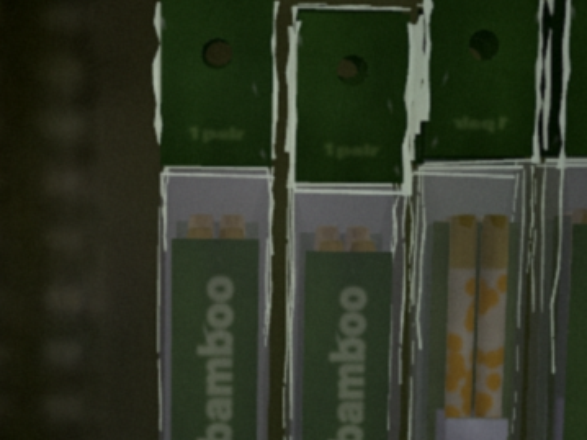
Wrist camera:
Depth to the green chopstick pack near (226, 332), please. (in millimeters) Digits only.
182
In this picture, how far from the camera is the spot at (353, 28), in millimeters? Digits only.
179
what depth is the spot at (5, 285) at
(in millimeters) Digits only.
199
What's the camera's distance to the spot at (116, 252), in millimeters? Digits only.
200
